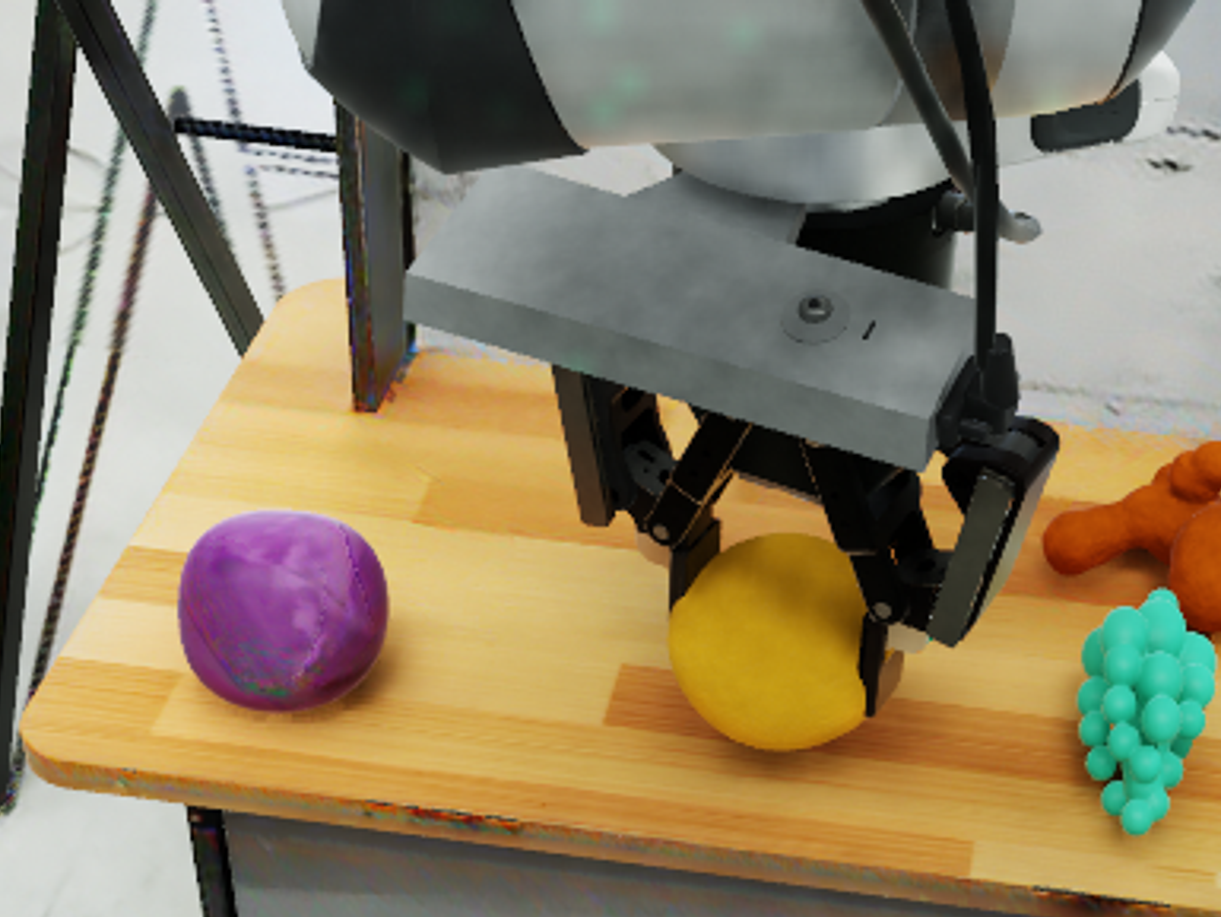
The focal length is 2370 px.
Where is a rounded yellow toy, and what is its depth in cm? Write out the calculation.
Pixel: (743, 626)
Endpoints: (767, 533), (767, 748)
Span in the image = 748 - 533 = 215 px
True span ~ 6.4 cm
Depth = focal length * true span / span in the image = 2370 * 6.4 / 215 = 70.5 cm
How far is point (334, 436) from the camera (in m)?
0.847
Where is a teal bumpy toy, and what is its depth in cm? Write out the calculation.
Pixel: (1165, 661)
Endpoints: (1078, 705), (1204, 720)
Span in the image = sqrt((1204 - 1078)**2 + (720 - 705)**2) = 127 px
True span ~ 3.8 cm
Depth = focal length * true span / span in the image = 2370 * 3.8 / 127 = 70.9 cm
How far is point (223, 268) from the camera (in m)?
1.628
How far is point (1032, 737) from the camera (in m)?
0.729
